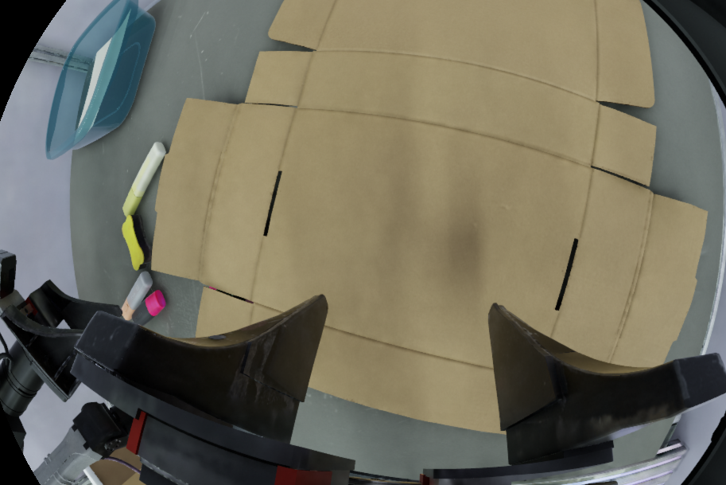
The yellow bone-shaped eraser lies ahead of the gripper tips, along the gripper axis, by 8 cm.
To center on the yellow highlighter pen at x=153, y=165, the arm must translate left.
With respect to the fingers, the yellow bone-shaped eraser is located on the left.
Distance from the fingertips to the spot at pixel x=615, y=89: 24 cm.
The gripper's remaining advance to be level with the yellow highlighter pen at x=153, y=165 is 15 cm.
